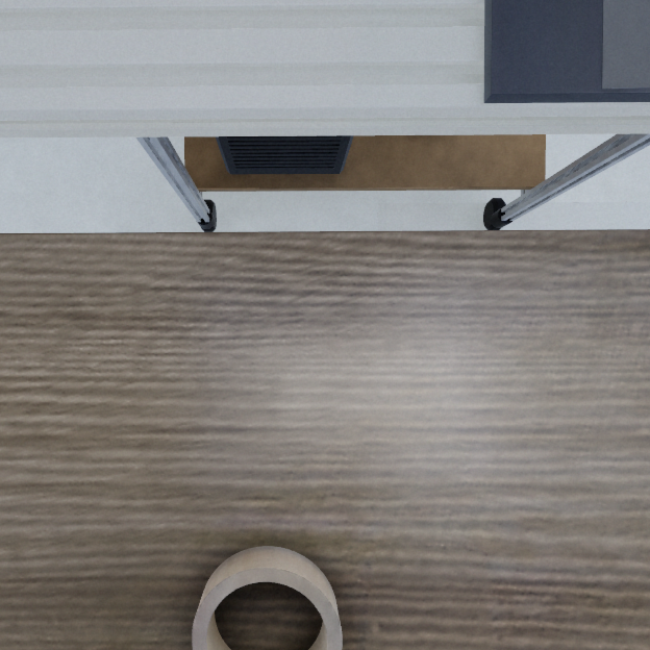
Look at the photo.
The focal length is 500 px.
the spot at (595,555) distance to camera ... 15.6 cm.
the spot at (236,245) depth (from camera) ... 15.1 cm.
Euclidean distance the spot at (595,555) to the spot at (81,464) ... 15.9 cm.
the spot at (81,464) depth (from camera) ... 14.4 cm.
estimated depth of the spot at (81,529) ... 14.3 cm.
direct distance the spot at (540,277)–the spot at (34,429) ... 16.0 cm.
lens-to-spot at (540,277) distance ... 15.8 cm.
the spot at (34,429) camera range ... 14.3 cm.
